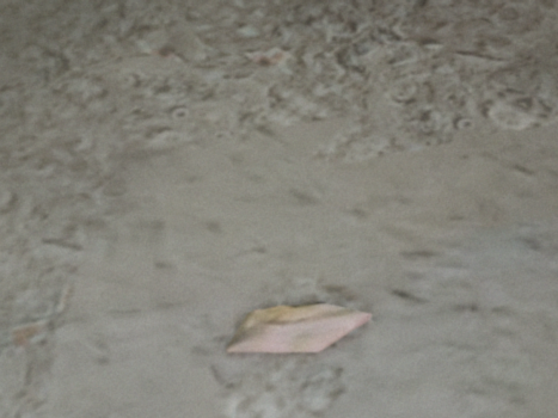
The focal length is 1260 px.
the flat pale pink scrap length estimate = 0.084 metres
